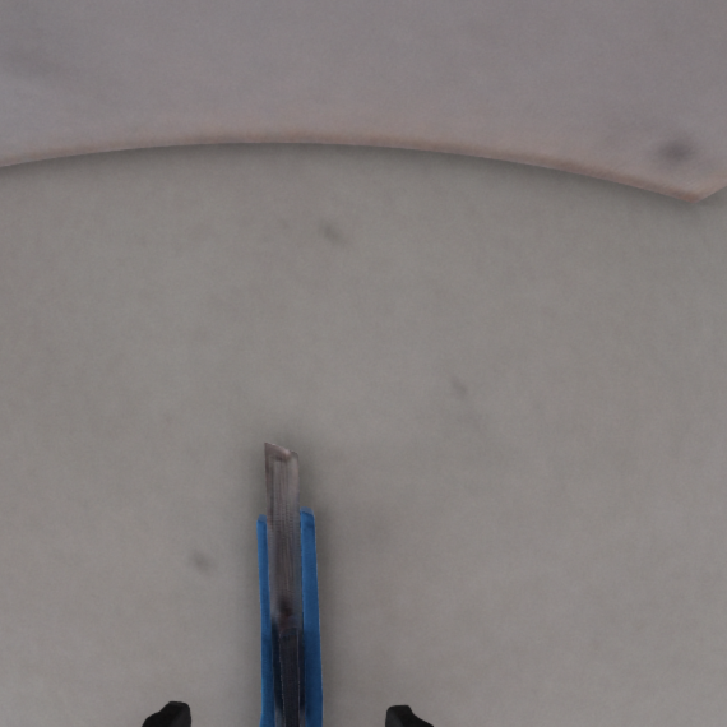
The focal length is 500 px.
Input: The blue box cutter at (295, 552): less than 0.06 metres from camera?
Output: No.
Input: distance camera the spot at pixel (199, 50)
Output: 0.110 metres.
Input: How far away does the spot at pixel (297, 554) sit from the point where this was shot?
Output: 0.140 metres.
